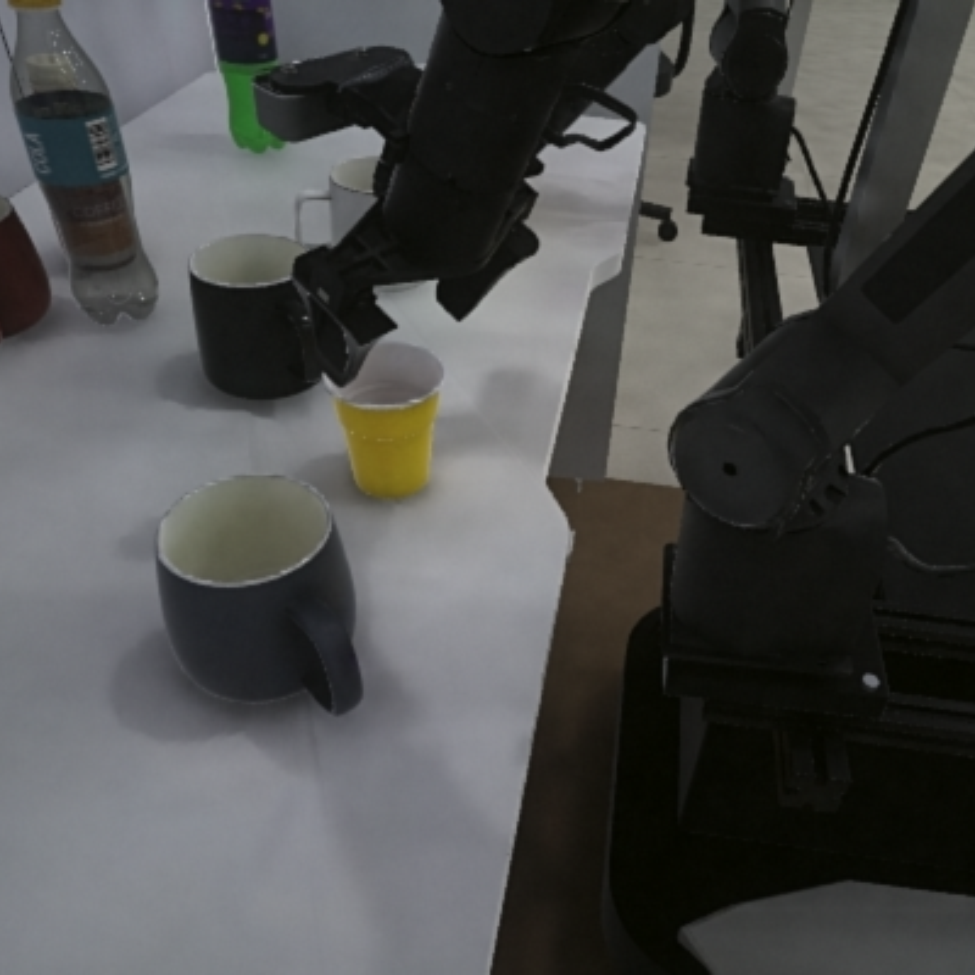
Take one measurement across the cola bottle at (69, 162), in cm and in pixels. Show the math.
True size ≈ 6.2 cm
Opposite edges: (34, 173), (124, 146)
Size in the image = √((124 − 34)² + (173 − 146)²) = 94 px
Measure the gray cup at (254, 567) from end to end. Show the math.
True size ≈ 11.4 cm
Opposite edges: (247, 472), (265, 701)
Size in the image = √((265 − 247)² + (701 − 472)²) = 230 px
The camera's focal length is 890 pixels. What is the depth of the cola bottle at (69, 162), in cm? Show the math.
Depth = focal length × true size ÷ size in the image = 890 × 6.2 ÷ 94 = 58.7 cm
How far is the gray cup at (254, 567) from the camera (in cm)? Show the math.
Depth = focal length × true size ÷ size in the image = 890 × 11.4 ÷ 230 = 44.1 cm
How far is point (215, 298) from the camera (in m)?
0.59
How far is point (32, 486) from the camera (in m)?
0.56
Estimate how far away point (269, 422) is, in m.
0.62
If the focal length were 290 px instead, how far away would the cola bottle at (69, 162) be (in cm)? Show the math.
Depth = focal length × true size ÷ size in the image = 290 × 6.2 ÷ 94 = 19.1 cm
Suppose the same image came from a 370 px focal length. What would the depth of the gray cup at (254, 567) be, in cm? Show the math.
Depth = focal length × true size ÷ size in the image = 370 × 11.4 ÷ 230 = 18.3 cm
